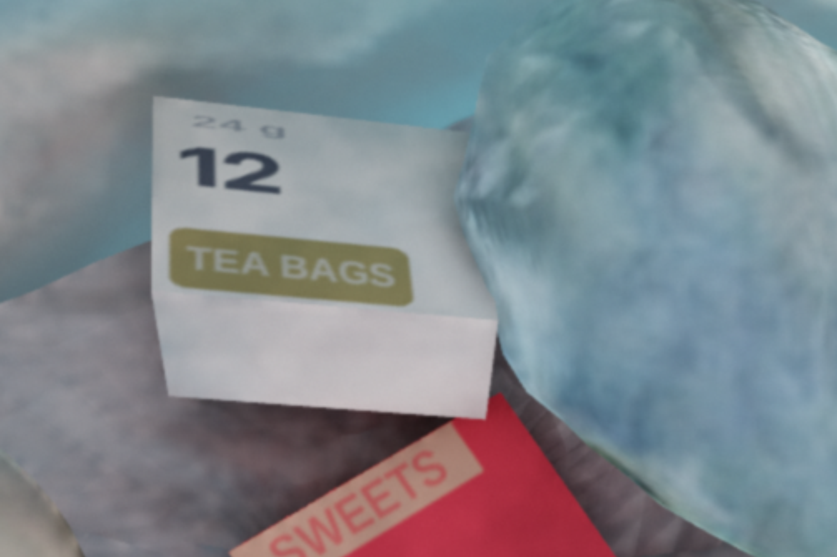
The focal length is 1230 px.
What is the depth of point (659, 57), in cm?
19.9
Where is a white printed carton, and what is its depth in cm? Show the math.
Location: (390, 295)
Opposite edges: (151, 245), (479, 269)
Size in pixels = √((479 - 151)² + (269 - 245)²) = 329 px
True size ≈ 5.1 cm
Distance from the camera = focal length · true size / size in pixels = 1230 · 5.1 / 329 = 19.1 cm
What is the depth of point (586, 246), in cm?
18.9
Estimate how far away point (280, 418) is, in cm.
23.1
